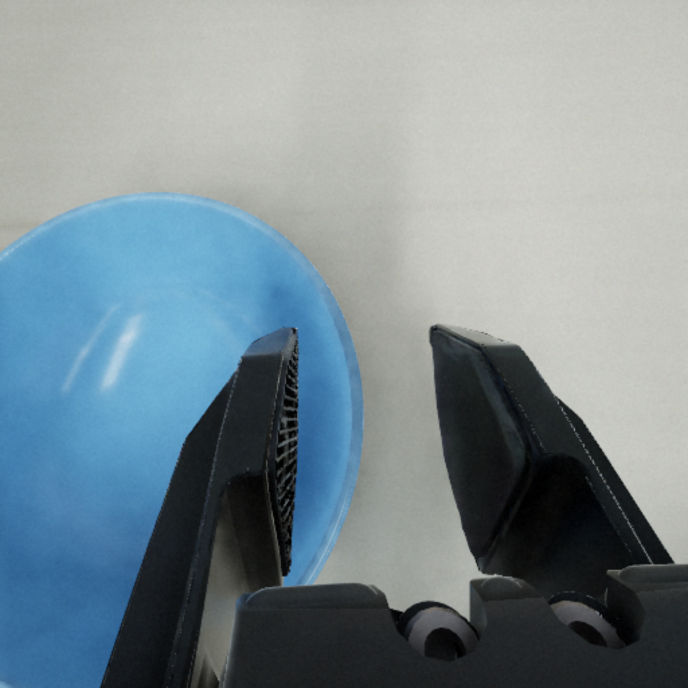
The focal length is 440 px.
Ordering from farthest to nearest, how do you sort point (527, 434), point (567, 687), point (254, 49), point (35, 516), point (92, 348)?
point (254, 49), point (92, 348), point (35, 516), point (527, 434), point (567, 687)

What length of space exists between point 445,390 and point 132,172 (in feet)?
0.615

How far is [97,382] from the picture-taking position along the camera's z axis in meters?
0.167

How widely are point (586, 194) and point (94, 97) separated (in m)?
0.234

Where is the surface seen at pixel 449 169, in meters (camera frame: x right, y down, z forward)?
(0.044, -0.072, 0.182)

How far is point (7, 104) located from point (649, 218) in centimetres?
30.6

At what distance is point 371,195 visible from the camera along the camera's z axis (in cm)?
18.4

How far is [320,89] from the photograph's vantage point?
0.201 m

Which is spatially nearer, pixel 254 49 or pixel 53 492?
pixel 53 492

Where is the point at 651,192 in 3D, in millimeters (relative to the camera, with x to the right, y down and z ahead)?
(118, -58, 168)

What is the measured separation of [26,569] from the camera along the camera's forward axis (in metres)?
0.132

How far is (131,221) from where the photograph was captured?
13.8cm

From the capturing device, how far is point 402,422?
16.0 cm

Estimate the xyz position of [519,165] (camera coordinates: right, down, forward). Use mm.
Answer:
(71, -72, 178)

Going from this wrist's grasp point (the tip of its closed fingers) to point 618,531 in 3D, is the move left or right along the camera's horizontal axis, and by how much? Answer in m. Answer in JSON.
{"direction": "right", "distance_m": 0.027}

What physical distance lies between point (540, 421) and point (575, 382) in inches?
4.24

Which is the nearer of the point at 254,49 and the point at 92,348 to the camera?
the point at 92,348

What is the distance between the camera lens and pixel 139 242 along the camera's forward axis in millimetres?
147

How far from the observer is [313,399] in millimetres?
151

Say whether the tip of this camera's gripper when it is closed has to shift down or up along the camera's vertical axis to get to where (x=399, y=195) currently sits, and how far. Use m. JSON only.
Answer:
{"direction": "up", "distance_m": 0.061}

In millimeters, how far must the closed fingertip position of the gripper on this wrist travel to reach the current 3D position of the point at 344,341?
4

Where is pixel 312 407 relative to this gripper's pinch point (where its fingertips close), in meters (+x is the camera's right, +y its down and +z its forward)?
(-0.014, 0.023, 0.043)

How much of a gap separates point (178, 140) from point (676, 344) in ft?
0.731

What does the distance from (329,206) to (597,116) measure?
0.377 feet

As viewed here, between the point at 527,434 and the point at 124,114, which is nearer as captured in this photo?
the point at 527,434

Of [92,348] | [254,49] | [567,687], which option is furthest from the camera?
[254,49]

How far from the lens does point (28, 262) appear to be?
0.451 feet
